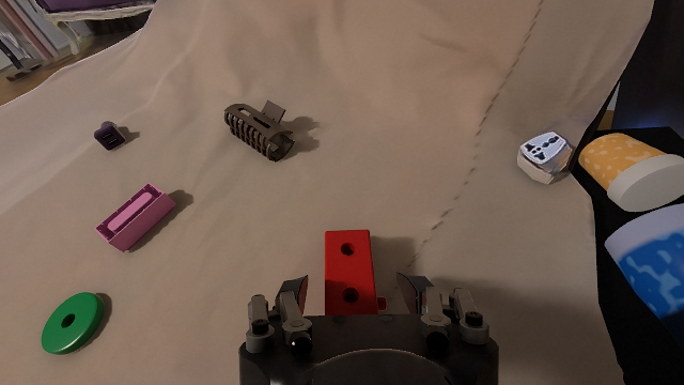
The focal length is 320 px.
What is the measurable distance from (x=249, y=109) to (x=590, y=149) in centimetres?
37.7

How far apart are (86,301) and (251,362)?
0.825 feet

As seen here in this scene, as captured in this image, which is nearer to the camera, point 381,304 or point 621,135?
point 381,304

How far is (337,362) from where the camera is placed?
0.283 feet

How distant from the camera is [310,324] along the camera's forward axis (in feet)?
0.383

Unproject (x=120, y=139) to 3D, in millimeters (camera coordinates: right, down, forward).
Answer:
(-296, -71, 422)

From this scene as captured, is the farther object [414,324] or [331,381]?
[414,324]

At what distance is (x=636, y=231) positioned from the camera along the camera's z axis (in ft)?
0.801

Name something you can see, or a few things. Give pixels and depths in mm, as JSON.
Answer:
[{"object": "red rectangular block", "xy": [356, 270], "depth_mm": 222}, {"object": "white travel plug adapter", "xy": [546, 148], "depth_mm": 322}, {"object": "pink toy brick", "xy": [124, 224], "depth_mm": 299}, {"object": "purple car charger", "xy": [110, 137], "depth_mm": 415}, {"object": "green disc", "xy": [66, 337], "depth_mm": 251}]

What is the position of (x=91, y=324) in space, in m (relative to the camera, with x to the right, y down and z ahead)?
(-0.202, 0.106, 0.255)

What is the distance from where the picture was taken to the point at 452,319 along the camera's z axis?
0.157 m

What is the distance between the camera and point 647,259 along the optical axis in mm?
236

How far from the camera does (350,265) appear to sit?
0.224m

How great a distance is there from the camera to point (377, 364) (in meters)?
0.080

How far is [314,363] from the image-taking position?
102 mm

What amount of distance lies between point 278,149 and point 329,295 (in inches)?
8.10

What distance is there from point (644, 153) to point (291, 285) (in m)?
0.346

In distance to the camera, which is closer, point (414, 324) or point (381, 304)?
point (414, 324)
